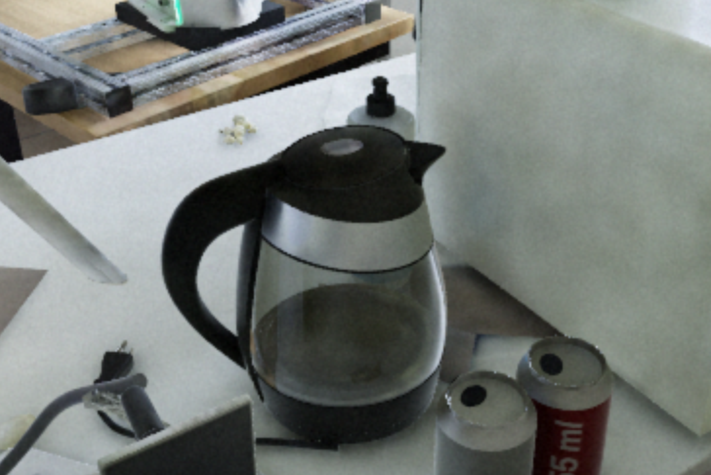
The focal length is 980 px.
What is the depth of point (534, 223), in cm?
85.3
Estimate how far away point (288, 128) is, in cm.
126.5
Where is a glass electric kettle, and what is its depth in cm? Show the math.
Location: (313, 274)
Edges: (301, 136), (305, 429)
Apparent size = sqrt((305 - 301)^2 + (429 - 136)^2) = 293 px
Physical size: about 22.7 cm
Depth = focal length * physical size / apparent size = 980 * 22.7 / 293 = 75.9 cm
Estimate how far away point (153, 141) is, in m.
1.237
